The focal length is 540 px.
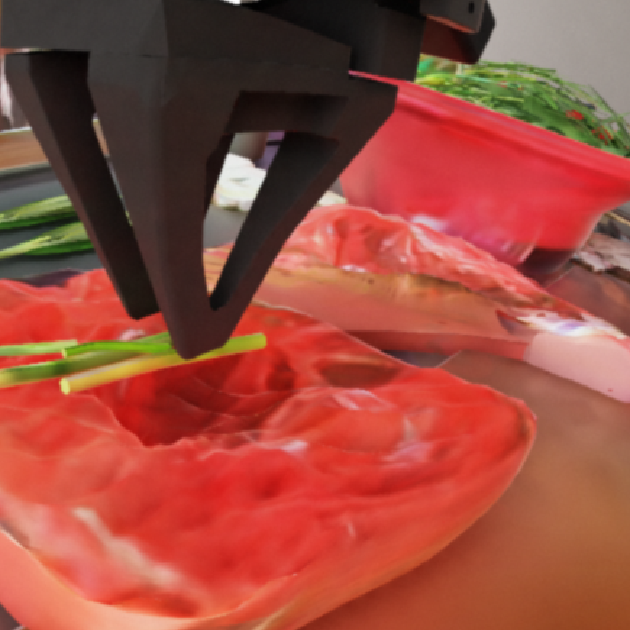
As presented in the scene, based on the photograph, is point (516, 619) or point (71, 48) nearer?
point (71, 48)

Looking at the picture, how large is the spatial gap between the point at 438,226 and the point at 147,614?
1.105 feet

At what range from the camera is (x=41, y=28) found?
88mm

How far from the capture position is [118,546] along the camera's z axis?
7.3cm

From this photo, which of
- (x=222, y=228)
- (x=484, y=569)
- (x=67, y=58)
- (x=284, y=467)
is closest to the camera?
(x=67, y=58)

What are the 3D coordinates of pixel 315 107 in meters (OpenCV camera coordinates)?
(0.001, -0.043, 0.107)

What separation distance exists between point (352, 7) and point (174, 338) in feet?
0.278

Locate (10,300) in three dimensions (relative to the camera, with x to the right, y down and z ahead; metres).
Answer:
(-0.112, -0.008, 0.177)

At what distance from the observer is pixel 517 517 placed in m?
0.166

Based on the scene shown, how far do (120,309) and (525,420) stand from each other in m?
0.139

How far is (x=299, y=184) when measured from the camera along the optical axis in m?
0.120

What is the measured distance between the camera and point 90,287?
229mm

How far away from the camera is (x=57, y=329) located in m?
0.175

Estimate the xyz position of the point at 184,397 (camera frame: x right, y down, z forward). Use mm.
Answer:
(-43, 27, 171)

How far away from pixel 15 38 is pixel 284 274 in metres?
0.200

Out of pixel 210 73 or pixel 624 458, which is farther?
pixel 624 458

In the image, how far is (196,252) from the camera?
10.8 centimetres

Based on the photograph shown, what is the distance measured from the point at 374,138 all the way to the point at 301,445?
0.924 ft

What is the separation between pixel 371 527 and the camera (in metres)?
0.107

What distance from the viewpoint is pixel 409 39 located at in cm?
10.1

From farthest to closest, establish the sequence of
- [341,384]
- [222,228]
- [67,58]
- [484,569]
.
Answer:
[222,228] → [341,384] → [484,569] → [67,58]

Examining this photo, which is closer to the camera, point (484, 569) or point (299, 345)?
point (484, 569)

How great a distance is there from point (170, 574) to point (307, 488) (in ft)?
0.153
